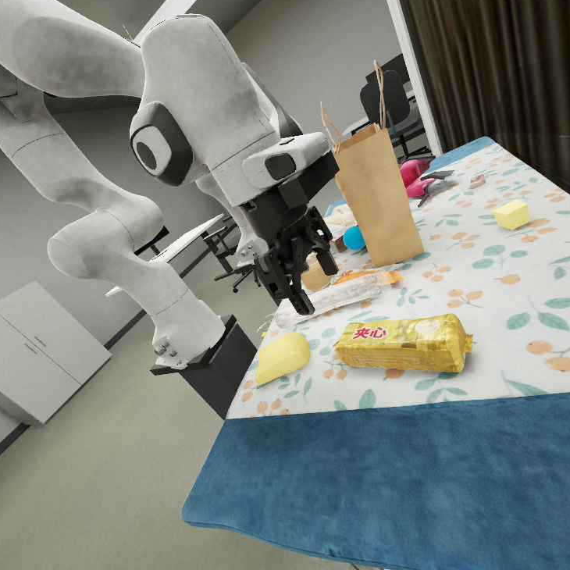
camera proximity point (140,263) vs the yellow sponge at (293,352)	the yellow sponge at (293,352)
extra depth of point (411,160) over the brown paper bag at (377,185)	0.279 m
point (300,213) z distance from camera	0.336 m
point (101,184) camera distance	0.581 m
further back: the small yellow cube block at (518,211) or the gold snack package at (372,342)	the small yellow cube block
